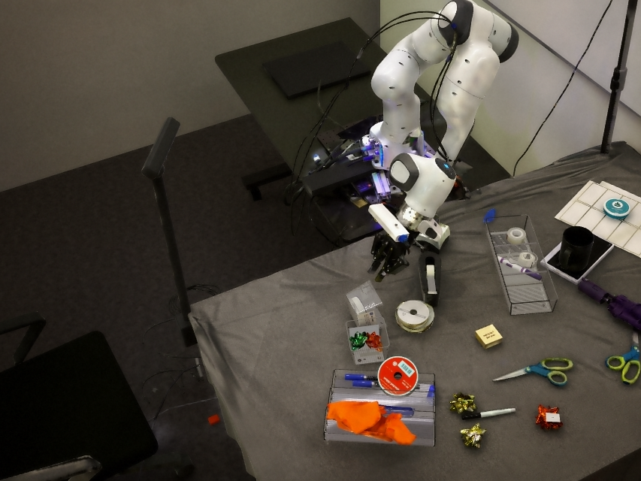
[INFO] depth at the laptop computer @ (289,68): 3.04 m
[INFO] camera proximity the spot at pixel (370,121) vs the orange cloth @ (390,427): the orange cloth @ (390,427)
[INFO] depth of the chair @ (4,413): 2.35 m
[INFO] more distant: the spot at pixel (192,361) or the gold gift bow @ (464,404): the spot at pixel (192,361)
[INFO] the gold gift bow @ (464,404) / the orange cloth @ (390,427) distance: 0.23 m
